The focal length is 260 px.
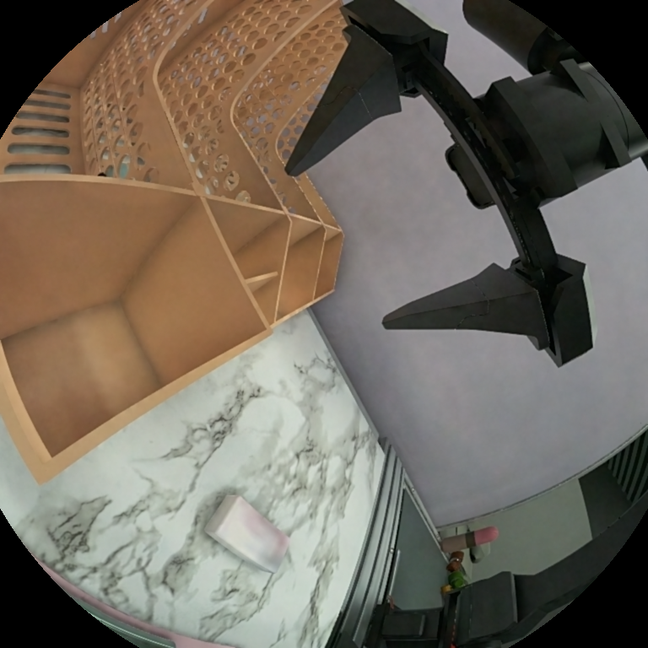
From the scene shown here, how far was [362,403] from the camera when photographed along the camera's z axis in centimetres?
39.4

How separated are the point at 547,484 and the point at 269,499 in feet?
1.868

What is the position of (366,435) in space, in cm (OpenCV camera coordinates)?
(5.9, 15.4, 32.7)

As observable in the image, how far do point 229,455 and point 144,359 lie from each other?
0.262 feet

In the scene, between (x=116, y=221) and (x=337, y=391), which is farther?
(x=337, y=391)

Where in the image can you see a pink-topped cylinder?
[461,544]

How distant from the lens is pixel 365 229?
1.090 ft

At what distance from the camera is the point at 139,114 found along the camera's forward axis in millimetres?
80

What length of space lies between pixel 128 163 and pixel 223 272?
18.7 cm

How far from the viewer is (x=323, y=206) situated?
11.89 inches

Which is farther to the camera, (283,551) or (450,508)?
(450,508)

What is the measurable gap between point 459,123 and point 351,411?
0.318 m

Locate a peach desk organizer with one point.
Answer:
(110, 350)

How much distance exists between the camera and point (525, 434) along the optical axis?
316mm

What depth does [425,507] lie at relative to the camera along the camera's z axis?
412 millimetres

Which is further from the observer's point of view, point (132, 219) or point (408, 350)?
point (408, 350)

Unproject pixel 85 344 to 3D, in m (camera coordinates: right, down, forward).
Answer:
(-0.120, 0.010, 0.090)

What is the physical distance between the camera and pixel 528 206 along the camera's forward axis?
78 mm

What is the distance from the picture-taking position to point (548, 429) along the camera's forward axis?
299mm
